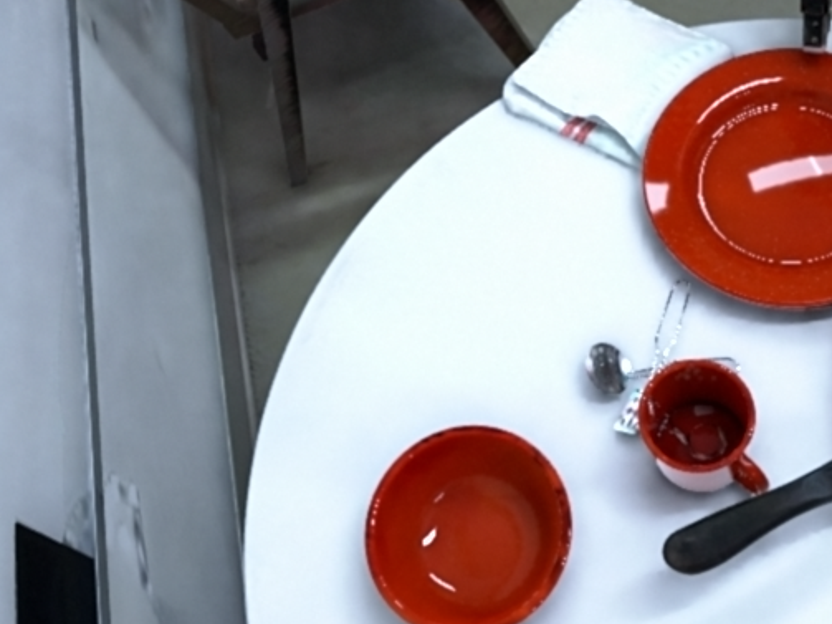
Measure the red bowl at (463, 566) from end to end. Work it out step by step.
True size ≈ 16.6 cm
Endpoints: (392, 608), (545, 455)
Size in the image = √((545 - 392)² + (608 - 455)²) = 216 px
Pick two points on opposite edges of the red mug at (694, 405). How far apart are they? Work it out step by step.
True size ≈ 11.2 cm
Endpoints: (686, 359), (711, 491)
Size in the image = √((711 - 686)² + (491 - 359)²) = 134 px
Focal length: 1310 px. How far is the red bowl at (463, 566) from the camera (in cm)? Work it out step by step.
Depth = focal length · true size / size in the image = 1310 · 16.6 / 216 = 100.7 cm
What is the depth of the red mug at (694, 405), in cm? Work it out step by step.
Depth = focal length · true size / size in the image = 1310 · 11.2 / 134 = 109.5 cm
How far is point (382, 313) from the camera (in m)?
1.198
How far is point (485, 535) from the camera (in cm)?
107.6
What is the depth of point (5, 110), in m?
1.398
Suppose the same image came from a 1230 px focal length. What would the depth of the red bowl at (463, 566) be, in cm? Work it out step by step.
Depth = focal length · true size / size in the image = 1230 · 16.6 / 216 = 94.5 cm
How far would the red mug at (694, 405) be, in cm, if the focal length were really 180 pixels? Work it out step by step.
Depth = focal length · true size / size in the image = 180 · 11.2 / 134 = 15.0 cm
